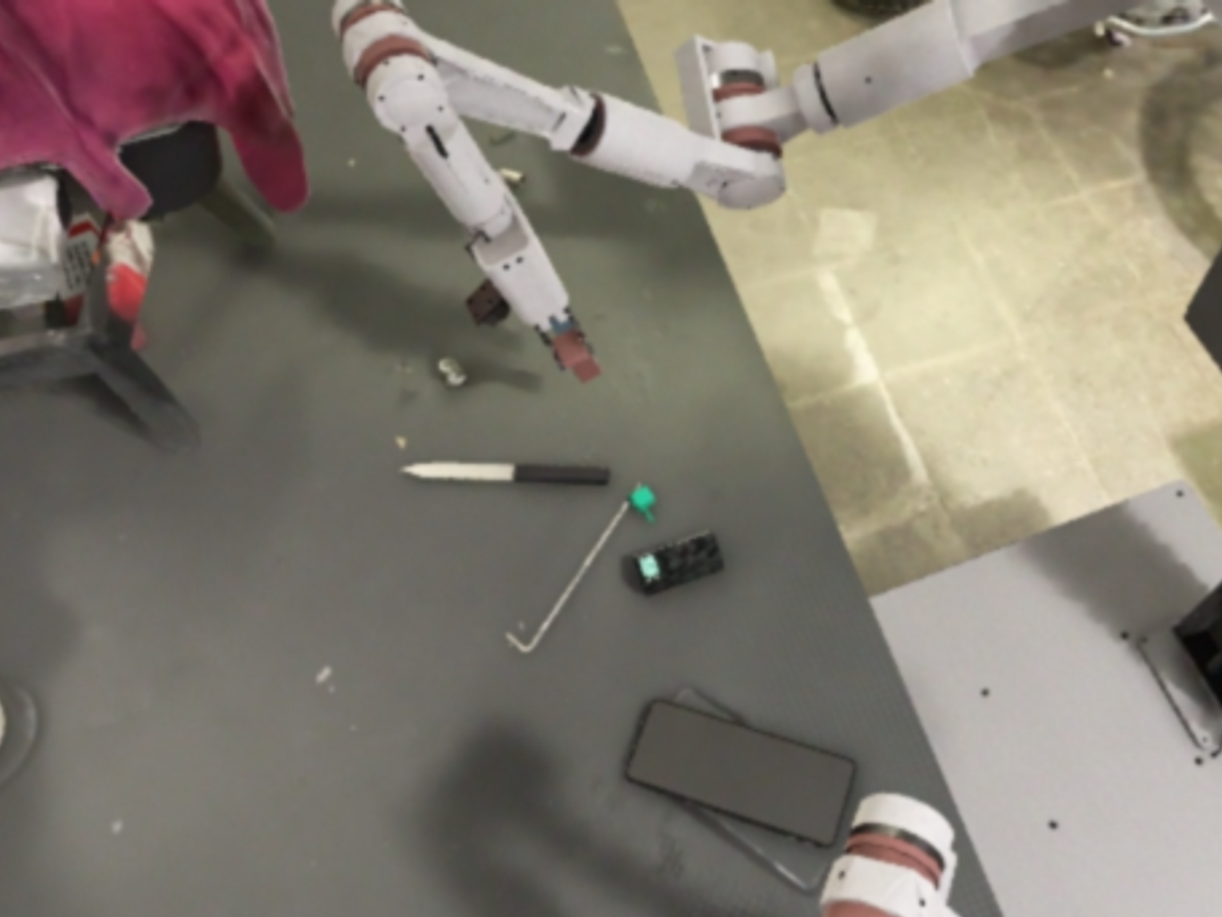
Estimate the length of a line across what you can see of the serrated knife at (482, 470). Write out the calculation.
Real size ~ 19.4 cm
Opposite edges: (407, 467), (610, 477)
Size in the image = sqrt((610 - 407)**2 + (477 - 467)**2) = 203 px
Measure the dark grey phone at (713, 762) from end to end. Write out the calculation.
Real size ~ 17.8 cm
Opposite edges: (638, 737), (846, 806)
Size in the image = sqrt((846 - 638)**2 + (806 - 737)**2) = 219 px
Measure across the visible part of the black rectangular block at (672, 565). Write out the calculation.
Real size ~ 7.6 cm
Opposite edges: (638, 578), (720, 549)
Size in the image = sqrt((720 - 638)**2 + (578 - 549)**2) = 87 px
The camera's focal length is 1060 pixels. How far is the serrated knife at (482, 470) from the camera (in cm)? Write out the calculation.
Distance = focal length * real size / size in the image = 1060 * 19.4 / 203 = 101.3 cm
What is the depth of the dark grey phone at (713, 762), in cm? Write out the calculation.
Distance = focal length * real size / size in the image = 1060 * 17.8 / 219 = 86.2 cm
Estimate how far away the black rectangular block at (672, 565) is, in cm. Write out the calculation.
Distance = focal length * real size / size in the image = 1060 * 7.6 / 87 = 92.6 cm
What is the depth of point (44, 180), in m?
0.859
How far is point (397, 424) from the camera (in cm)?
102.8
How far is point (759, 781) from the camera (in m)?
0.855
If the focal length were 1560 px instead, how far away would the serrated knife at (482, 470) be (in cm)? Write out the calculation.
Distance = focal length * real size / size in the image = 1560 * 19.4 / 203 = 149.1 cm
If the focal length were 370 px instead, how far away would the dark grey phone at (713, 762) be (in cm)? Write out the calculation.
Distance = focal length * real size / size in the image = 370 * 17.8 / 219 = 30.1 cm
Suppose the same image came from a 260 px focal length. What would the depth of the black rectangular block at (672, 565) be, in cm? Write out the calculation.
Distance = focal length * real size / size in the image = 260 * 7.6 / 87 = 22.7 cm
